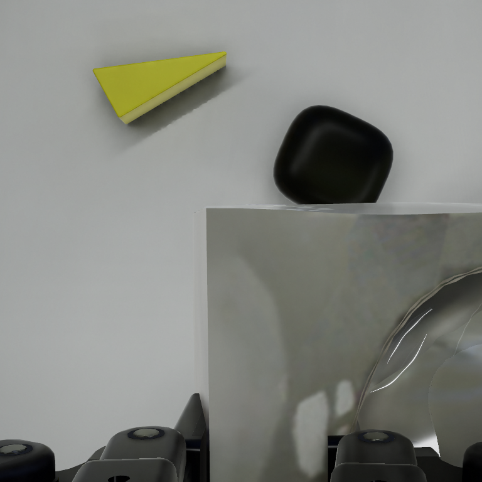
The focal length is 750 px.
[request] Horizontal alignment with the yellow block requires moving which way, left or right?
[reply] Left.
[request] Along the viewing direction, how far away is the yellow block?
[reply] 353 mm.
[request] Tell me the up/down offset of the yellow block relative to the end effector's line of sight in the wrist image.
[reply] 105 mm up.
